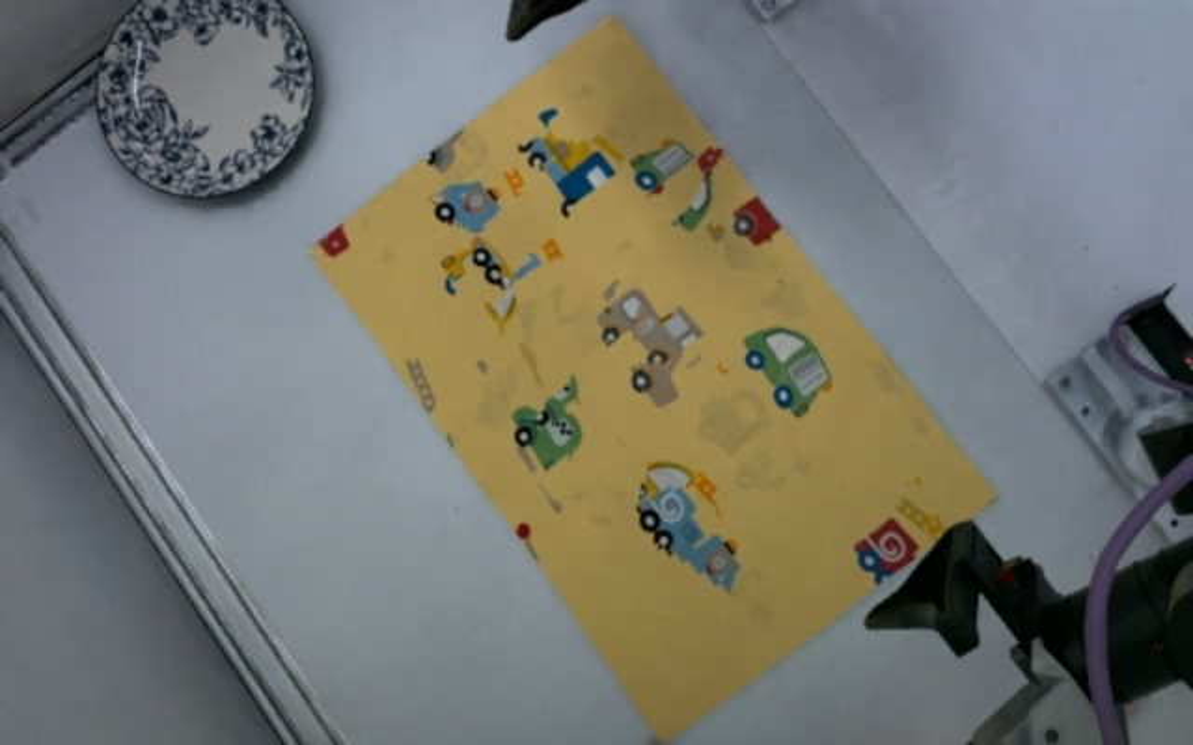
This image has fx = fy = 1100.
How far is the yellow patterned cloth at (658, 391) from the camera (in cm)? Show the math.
Real size: about 56.5 cm
Endpoints: (461, 128), (831, 621)
Apparent size = sqrt((831 - 461)^2 + (621 - 128)^2) = 616 px
Distance from the camera = focal length * real size / apparent size = 1100 * 56.5 / 616 = 100.9 cm
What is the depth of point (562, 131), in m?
1.030
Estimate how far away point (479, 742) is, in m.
1.007
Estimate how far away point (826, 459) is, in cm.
98.6
